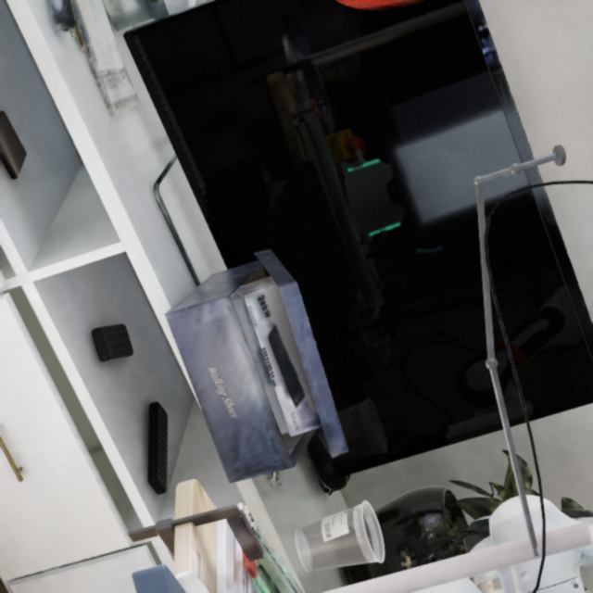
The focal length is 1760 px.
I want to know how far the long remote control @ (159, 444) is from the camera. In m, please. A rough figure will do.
roughly 3.2 m

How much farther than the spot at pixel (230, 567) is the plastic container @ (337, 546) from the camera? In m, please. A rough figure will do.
roughly 0.7 m

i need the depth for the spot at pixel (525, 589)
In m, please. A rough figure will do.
roughly 2.4 m

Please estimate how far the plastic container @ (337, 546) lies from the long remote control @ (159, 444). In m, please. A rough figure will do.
roughly 0.4 m

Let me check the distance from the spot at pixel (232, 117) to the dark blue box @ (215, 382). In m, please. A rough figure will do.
roughly 0.5 m

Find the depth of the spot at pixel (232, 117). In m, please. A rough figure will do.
roughly 3.0 m

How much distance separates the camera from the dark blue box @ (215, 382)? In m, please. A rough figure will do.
roughly 2.9 m

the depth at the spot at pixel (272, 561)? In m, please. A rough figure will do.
roughly 2.5 m

